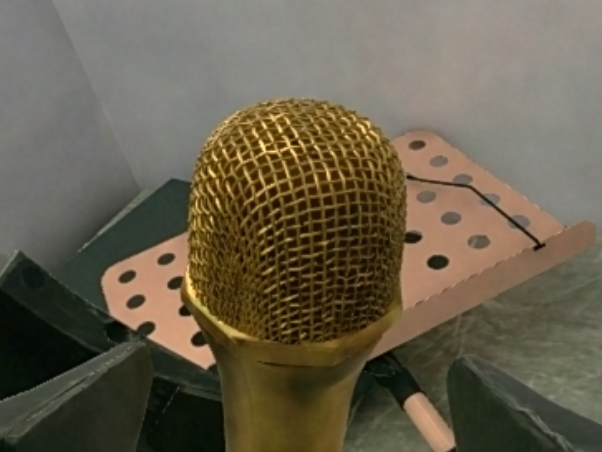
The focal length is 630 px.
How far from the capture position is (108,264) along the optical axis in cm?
77.9

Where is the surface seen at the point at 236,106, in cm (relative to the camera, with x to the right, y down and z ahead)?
(-8.6, -15.6, 83.9)

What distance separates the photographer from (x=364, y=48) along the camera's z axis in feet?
2.31

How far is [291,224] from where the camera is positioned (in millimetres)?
110

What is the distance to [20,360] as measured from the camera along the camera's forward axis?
0.20m

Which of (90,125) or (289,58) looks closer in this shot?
(289,58)

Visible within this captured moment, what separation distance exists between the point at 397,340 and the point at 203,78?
0.49 m

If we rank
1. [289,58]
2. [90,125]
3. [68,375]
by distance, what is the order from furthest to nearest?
[90,125] → [289,58] → [68,375]

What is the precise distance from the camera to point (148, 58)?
857 millimetres

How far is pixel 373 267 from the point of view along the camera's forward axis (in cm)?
11.9

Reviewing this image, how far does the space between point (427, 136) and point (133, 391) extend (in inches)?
24.44

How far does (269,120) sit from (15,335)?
5.08 inches

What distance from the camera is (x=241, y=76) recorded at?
2.642 feet

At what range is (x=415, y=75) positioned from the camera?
69.3 cm

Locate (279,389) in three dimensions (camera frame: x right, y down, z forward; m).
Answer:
(-0.005, 0.036, 0.135)

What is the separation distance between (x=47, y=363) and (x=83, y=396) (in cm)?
10.8
